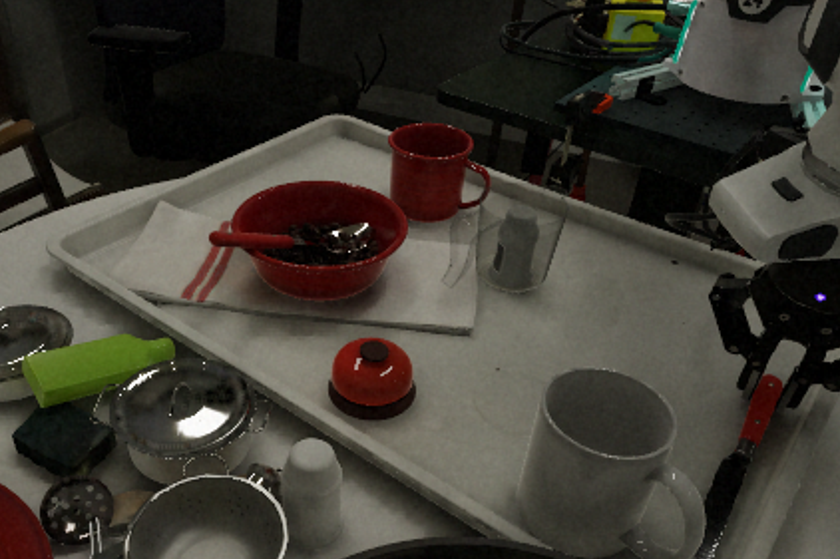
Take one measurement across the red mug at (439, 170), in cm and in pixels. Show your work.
Physical span: about 11.2 cm
Edges: (438, 123), (441, 220)
Span in pixels = sqrt((441 - 438)^2 + (220 - 123)^2) = 97 px
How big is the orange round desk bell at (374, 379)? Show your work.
Physical span: about 6.6 cm
Edges: (328, 379), (414, 379)
Span in pixels = 414 - 328 = 86 px
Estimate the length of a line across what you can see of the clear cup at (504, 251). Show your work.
Physical span: about 10.9 cm
Edges: (500, 291), (512, 181)
Span in pixels = sqrt((512 - 500)^2 + (291 - 181)^2) = 111 px
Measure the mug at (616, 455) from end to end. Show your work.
Physical span: about 11.8 cm
Edges: (605, 556), (625, 374)
Span in pixels = sqrt((625 - 605)^2 + (556 - 374)^2) = 183 px
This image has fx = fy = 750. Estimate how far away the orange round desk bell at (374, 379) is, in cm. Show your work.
Distance = focal length * physical span / span in pixels = 750 * 6.6 / 86 = 57.6 cm
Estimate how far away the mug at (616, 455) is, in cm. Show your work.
Distance = focal length * physical span / span in pixels = 750 * 11.8 / 183 = 48.4 cm
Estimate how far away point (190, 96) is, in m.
1.770
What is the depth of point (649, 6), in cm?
99.4
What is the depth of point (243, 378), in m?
0.561
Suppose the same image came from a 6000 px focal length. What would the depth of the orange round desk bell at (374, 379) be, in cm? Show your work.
Distance = focal length * physical span / span in pixels = 6000 * 6.6 / 86 = 460.5 cm
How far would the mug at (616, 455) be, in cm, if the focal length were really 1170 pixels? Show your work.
Distance = focal length * physical span / span in pixels = 1170 * 11.8 / 183 = 75.4 cm
